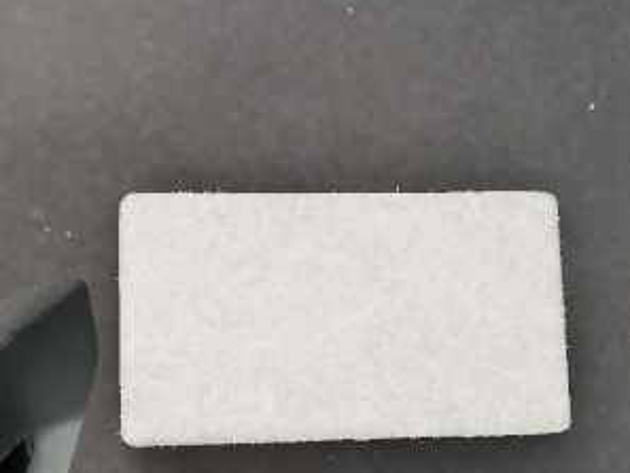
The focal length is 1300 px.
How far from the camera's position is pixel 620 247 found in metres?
0.349

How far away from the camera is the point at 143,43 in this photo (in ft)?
1.098

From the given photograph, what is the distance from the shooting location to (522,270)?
0.311 m

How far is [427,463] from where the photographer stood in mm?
330

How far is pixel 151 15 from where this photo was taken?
1.103ft

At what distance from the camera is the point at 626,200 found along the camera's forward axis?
35.1cm

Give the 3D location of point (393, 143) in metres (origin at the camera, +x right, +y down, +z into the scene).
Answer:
(0.021, -0.025, 0.343)

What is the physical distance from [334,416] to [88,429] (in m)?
0.064

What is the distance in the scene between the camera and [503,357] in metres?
0.307

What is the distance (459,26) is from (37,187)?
121mm

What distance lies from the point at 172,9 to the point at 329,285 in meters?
0.088

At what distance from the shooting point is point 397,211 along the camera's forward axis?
30.8cm

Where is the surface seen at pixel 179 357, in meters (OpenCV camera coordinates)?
(-0.031, 0.027, 0.295)

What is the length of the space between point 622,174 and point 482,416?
88 mm

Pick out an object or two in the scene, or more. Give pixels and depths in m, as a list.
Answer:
- white sponge [408, 268]: 0.306 m
